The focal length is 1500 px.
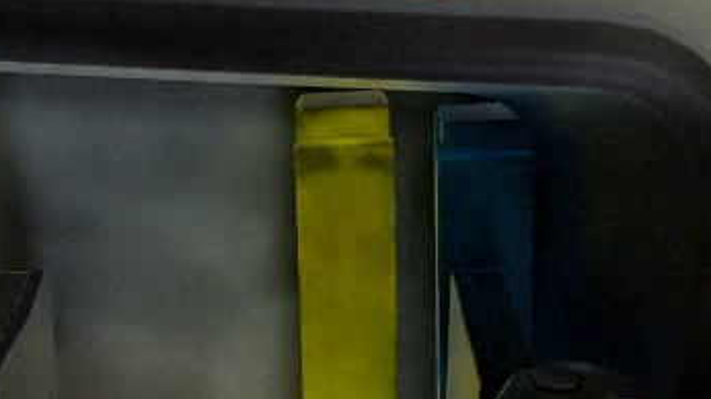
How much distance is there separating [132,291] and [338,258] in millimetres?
31

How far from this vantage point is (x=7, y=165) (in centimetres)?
20.3

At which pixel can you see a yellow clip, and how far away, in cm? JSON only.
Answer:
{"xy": [348, 149], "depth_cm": 19.4}

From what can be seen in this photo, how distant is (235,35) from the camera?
0.498 ft

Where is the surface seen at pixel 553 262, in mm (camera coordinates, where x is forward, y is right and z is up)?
(199, 26, -8)

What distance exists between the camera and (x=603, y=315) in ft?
0.606

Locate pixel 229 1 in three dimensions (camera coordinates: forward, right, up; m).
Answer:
(0.154, -0.013, 0.020)

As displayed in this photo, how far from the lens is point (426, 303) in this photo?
0.211 meters

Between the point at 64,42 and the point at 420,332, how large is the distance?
0.262 ft

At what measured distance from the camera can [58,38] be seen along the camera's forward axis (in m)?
0.151

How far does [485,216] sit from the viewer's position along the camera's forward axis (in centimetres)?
19.8

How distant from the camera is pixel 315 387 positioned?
204mm

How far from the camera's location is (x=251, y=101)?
0.660 ft
